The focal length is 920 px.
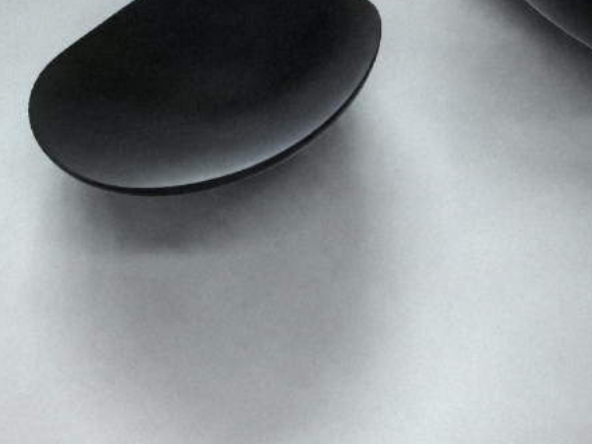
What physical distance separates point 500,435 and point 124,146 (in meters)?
0.091

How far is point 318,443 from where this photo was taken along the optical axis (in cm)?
15.7

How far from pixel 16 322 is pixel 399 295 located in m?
0.074

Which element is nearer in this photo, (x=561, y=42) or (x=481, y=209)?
(x=481, y=209)

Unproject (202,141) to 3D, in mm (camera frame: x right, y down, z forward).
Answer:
(-20, -17, 199)

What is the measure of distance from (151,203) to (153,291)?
0.083 ft

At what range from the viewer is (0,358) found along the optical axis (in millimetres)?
172

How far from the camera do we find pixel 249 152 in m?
0.179

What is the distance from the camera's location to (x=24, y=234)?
195 millimetres

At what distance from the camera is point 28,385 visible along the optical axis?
168mm

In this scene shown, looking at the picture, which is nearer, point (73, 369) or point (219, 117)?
point (73, 369)

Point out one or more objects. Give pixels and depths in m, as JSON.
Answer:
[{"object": "black serving spoon", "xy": [191, 105], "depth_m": 0.220}]

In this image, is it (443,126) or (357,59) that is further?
(443,126)

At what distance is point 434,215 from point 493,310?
27 millimetres

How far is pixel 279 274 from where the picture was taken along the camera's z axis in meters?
0.185

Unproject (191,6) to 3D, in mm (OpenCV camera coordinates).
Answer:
(-26, -55, 233)

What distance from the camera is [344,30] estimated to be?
21.0cm

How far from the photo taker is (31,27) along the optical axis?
0.819ft
